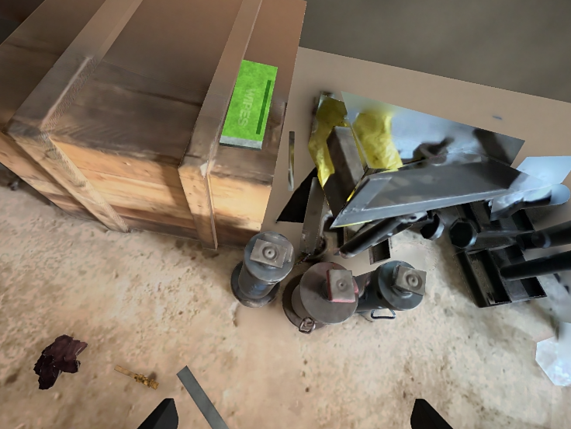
1. Determine whether the dark red cloth rag at <67, 346> is positioned at a distance of less than 260 mm from the camera. Answer in JSON.
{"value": false}
2. depth of the silver metal ruler at <201, 401>
Answer in mm. Answer in JSON.
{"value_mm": 625}
3. So is the brass fitting at <151, 383> further from the camera than 400 mm, would you say? Answer in JSON.
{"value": true}
4. The green packet at <249, 111> is how far from the camera, in mm? Answer in JSON.
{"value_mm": 512}
5. Which one's nearer, the point at <52, 0> or the point at <465, 226>? Answer in JSON.
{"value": "point at <52, 0>"}
6. How far is the silver metal ruler at <201, 401> away from the point at <465, 226>, in mm? Answer in JSON.
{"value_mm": 957}
